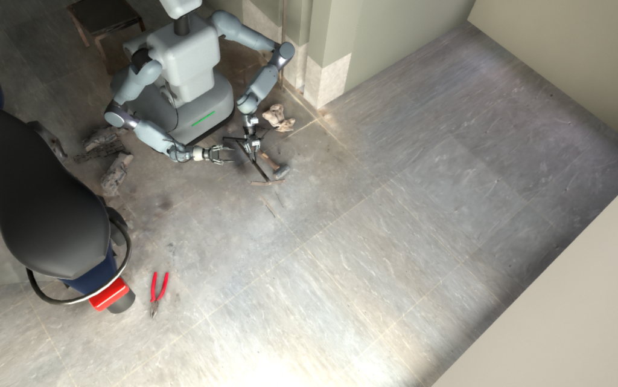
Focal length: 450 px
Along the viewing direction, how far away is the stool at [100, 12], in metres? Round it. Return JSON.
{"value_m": 2.8}
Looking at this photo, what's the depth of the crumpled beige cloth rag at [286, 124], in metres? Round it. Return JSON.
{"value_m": 2.8}
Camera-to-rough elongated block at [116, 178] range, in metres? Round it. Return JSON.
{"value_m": 2.5}
